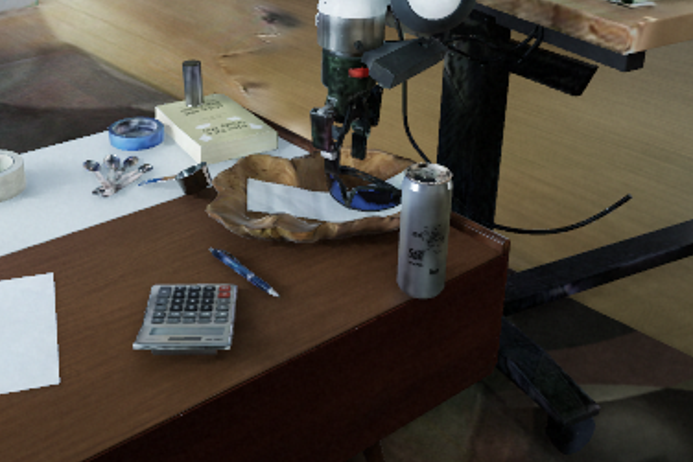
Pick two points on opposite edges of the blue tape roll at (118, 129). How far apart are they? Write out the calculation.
Real size ≈ 9.1 cm
Edges: (109, 134), (164, 134)
Apparent size = 164 - 109 = 55 px
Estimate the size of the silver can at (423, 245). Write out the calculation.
Real size ≈ 15.9 cm
Edges: (420, 298), (428, 164)
Apparent size = √((428 - 420)² + (298 - 164)²) = 134 px
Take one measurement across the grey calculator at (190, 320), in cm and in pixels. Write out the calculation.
Real size ≈ 10.1 cm
Edges: (143, 320), (234, 320)
Apparent size = 234 - 143 = 91 px
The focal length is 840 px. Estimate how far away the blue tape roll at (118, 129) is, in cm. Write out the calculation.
Depth = focal length × real size / apparent size = 840 × 9.1 / 55 = 139.0 cm
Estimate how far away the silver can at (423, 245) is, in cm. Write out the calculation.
Depth = focal length × real size / apparent size = 840 × 15.9 / 134 = 99.7 cm
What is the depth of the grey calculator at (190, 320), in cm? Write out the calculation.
Depth = focal length × real size / apparent size = 840 × 10.1 / 91 = 93.2 cm
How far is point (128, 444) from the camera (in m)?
0.794
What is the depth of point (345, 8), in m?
1.047
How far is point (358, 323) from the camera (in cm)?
95.4
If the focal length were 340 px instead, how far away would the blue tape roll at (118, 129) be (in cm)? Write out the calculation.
Depth = focal length × real size / apparent size = 340 × 9.1 / 55 = 56.3 cm
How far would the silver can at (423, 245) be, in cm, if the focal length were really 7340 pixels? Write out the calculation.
Depth = focal length × real size / apparent size = 7340 × 15.9 / 134 = 870.9 cm
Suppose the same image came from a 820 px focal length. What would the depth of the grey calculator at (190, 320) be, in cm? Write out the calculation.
Depth = focal length × real size / apparent size = 820 × 10.1 / 91 = 91.0 cm
